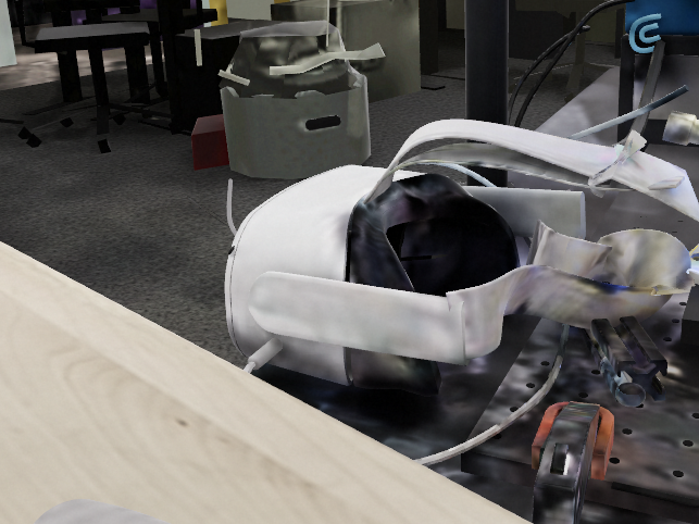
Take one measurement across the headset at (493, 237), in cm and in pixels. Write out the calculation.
Actual size ≈ 24.5 cm
Opposite edges: (229, 332), (683, 169)
Apparent size = √((683 - 229)² + (332 - 169)²) = 482 px
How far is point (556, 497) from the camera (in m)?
0.320
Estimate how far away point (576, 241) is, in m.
0.498
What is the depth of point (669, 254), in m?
0.482
